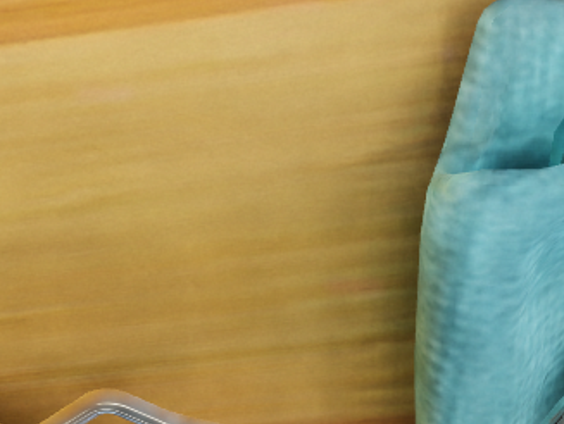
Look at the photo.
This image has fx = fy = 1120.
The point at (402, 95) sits 13.7 centimetres from the camera.
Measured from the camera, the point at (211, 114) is 13.5 centimetres away.
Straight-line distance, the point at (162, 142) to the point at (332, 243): 2.6 centimetres.
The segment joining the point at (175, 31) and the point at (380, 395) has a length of 6.0 centimetres.
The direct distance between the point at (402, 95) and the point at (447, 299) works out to 2.6 centimetres.
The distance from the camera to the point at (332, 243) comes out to 14.5 centimetres.
